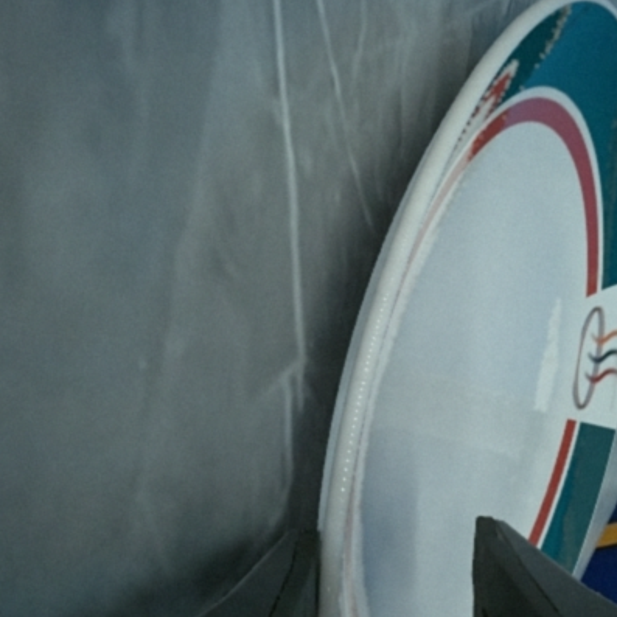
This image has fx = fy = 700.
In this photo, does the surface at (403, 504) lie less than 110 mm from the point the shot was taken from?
nope
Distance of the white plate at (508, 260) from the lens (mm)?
166 mm
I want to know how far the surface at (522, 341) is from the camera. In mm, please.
185 mm
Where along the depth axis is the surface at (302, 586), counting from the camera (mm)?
80 mm
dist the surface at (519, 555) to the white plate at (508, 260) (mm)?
91 mm
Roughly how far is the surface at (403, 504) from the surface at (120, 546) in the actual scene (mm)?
69 mm
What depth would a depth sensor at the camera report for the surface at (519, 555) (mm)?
89 mm
